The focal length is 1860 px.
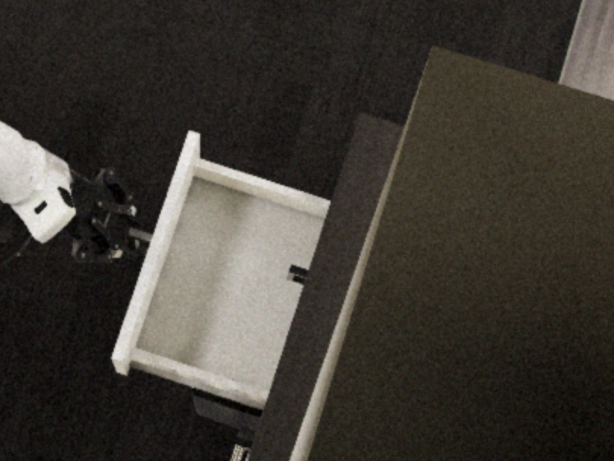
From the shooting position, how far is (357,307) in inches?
43.43

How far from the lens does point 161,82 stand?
400.5cm

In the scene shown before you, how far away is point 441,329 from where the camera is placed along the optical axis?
1.104 m

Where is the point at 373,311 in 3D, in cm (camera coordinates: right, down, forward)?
(3.9, 4.8, 110.3)

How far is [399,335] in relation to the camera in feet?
3.614

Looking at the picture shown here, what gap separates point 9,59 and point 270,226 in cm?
150.8

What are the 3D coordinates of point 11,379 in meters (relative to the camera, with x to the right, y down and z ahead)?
(-0.617, 0.312, 3.869)

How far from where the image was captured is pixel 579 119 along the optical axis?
1.132 meters

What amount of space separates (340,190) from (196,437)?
64.69 inches

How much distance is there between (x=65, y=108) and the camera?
3982 millimetres

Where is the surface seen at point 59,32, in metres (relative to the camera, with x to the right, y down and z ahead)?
(-0.535, -0.429, 4.011)

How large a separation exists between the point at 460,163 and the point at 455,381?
13.1cm

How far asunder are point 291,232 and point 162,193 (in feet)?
4.396

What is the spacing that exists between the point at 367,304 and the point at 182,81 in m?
2.943

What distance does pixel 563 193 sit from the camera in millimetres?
1123

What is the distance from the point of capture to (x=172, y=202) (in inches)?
99.13

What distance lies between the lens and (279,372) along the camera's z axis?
2276 mm
